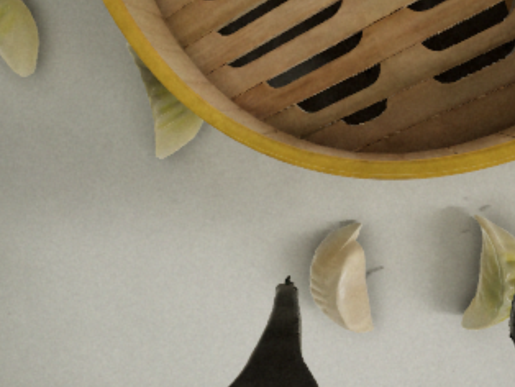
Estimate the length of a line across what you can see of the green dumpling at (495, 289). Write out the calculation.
True size: about 4.3 cm
Endpoints: (491, 326), (503, 227)
Size in pixels = sqrt((503 - 491)^2 + (326 - 227)^2) = 100 px
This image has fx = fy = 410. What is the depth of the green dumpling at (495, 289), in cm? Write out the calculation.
Distance = focal length * true size / size in pixels = 410 * 4.3 / 100 = 17.6 cm
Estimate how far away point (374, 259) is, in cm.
20.9
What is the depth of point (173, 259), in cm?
23.9
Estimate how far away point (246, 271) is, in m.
0.23
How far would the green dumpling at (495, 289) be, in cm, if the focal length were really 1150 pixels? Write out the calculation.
Distance = focal length * true size / size in pixels = 1150 * 4.3 / 100 = 49.5 cm
